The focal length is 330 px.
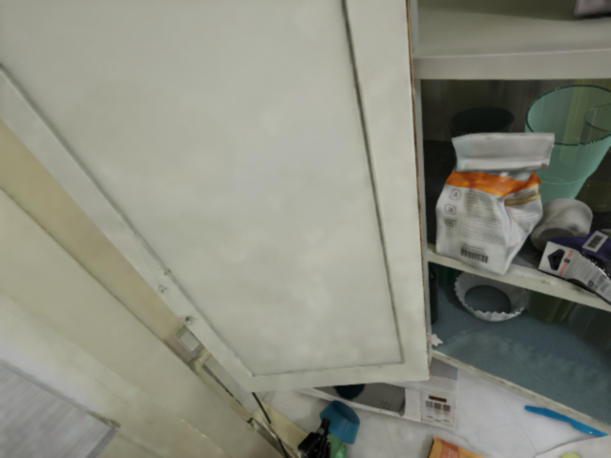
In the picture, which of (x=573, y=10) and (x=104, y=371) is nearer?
(x=573, y=10)

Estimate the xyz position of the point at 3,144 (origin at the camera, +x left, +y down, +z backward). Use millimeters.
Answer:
(418, -117, -459)

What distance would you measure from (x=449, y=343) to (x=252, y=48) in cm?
65.4

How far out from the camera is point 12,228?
0.48 metres

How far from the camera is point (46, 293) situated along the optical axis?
527 mm

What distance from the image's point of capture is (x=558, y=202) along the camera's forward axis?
1.372ft

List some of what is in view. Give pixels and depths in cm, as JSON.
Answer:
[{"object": "white paper coffee filter", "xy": [520, 295], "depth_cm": 68.6}, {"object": "tape roll box", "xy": [584, 270], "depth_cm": 36.8}, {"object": "white bag", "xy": [500, 180], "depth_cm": 37.5}, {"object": "blue bowl", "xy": [340, 419], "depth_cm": 85.1}]

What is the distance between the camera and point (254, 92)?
30.5 centimetres

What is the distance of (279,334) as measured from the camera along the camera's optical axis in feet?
1.92

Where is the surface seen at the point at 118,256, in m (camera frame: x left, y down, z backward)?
(0.349, 0.051, -0.621)

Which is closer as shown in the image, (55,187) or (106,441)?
(55,187)

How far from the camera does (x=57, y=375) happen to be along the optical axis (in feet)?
2.26

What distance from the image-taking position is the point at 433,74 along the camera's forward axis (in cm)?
29.1

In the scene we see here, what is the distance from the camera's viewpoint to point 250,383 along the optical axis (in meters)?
0.71

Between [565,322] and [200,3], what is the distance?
2.616 feet

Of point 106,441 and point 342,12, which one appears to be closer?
point 342,12

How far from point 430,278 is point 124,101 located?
55.3 centimetres

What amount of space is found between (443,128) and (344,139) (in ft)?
1.41
